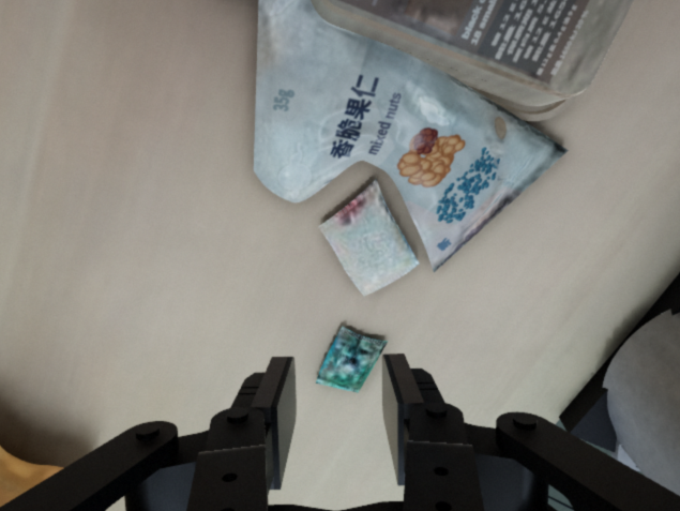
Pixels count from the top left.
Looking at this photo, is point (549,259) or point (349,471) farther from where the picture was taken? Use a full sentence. Of point (549,259) and point (349,471), the more distant from the viewpoint is point (349,471).
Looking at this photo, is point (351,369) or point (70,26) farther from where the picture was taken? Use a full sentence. Of point (351,369) and point (70,26), the more distant from the viewpoint is point (351,369).
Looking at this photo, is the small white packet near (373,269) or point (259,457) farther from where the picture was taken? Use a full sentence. Of the small white packet near (373,269) and point (259,457), the more distant from the viewpoint is the small white packet near (373,269).
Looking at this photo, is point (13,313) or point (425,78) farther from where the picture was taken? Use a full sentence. Of point (13,313) and point (425,78), the more distant from the viewpoint is point (13,313).
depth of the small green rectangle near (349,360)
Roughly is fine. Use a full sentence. The estimated depth of the small green rectangle near (349,360) from the camera is 36 cm.
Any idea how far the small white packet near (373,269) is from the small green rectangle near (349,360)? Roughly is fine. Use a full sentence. Measured in 3D, the distance from the small white packet near (373,269) to the small green rectangle near (349,360) is 8 cm.
